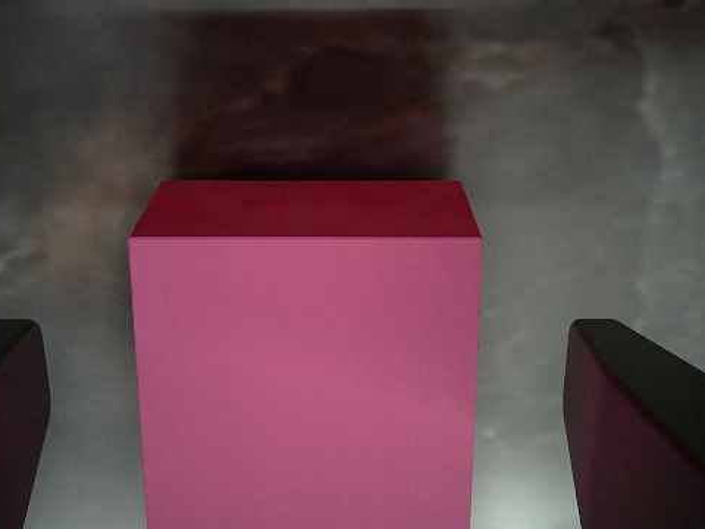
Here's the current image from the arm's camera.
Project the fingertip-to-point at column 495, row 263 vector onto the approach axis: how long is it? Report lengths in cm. Roughly 2.1 cm.
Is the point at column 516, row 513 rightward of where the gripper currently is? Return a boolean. True
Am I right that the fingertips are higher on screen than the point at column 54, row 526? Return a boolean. True.
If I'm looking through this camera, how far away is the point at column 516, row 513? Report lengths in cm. Roughly 13.8 cm.
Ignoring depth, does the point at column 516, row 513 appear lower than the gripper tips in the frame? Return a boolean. True.
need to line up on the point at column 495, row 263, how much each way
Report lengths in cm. Right 2.0 cm, then up 0.1 cm.
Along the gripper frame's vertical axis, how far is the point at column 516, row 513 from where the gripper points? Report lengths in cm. Down 3.1 cm.
